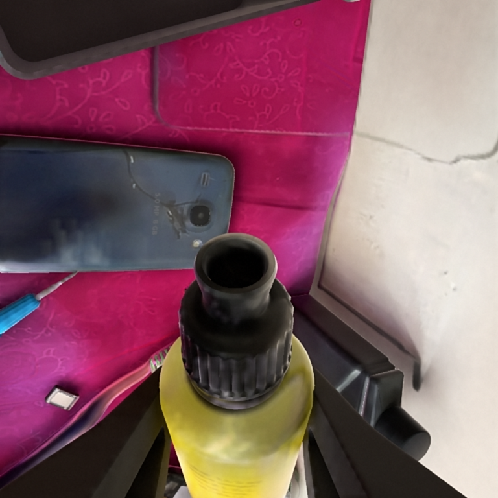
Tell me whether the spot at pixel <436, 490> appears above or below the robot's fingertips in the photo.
below
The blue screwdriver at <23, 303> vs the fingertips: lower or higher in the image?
higher
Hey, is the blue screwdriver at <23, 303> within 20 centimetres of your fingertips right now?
yes
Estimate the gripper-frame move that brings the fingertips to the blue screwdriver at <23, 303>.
left: 10.8 centimetres, down: 3.7 centimetres, forward: 9.7 centimetres
